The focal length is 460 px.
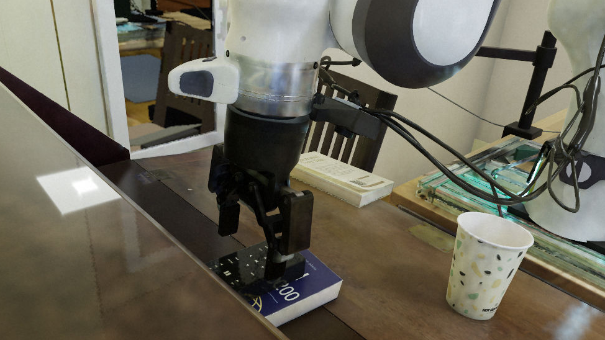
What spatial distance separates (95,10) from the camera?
3.663 ft

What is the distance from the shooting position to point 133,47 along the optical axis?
3.968 feet

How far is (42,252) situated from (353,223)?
59.7cm

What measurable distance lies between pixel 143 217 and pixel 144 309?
2.47 inches

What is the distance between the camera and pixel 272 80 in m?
0.383

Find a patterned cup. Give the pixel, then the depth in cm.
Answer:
(474, 261), 53.2 cm

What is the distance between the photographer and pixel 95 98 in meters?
1.208

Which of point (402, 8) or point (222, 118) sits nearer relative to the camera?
point (402, 8)

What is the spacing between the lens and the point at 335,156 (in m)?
1.327

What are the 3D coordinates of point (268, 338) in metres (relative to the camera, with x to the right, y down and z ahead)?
(-0.012, 0.058, 0.157)

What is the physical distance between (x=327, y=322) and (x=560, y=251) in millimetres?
445

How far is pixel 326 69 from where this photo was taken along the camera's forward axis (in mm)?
602

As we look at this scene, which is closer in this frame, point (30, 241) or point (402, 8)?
point (30, 241)

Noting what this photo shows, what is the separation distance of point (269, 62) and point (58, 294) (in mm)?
255

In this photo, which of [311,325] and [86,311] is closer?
[86,311]

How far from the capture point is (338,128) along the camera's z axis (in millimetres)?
460

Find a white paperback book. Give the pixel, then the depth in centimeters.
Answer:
(371, 185), 85.7 centimeters

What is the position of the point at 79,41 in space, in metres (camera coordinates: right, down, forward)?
(-0.544, -0.315, 1.131)

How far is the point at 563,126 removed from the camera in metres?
0.731
